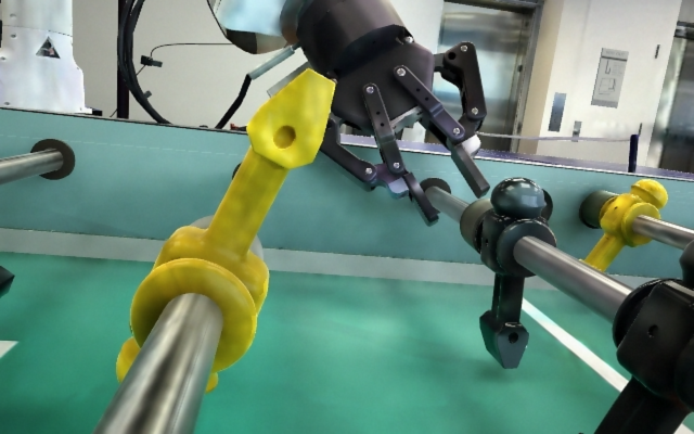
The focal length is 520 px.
camera proximity the surface at (52, 349) vs the surface at (362, 165): surface at (52, 349)
the surface at (432, 127) depth from viewpoint (inches): 14.9
depth margin the surface at (0, 90) over the surface at (447, 178) (inches): 18.8
the surface at (192, 131) depth (inches): 15.8
the surface at (228, 222) camera distance (inches): 5.5
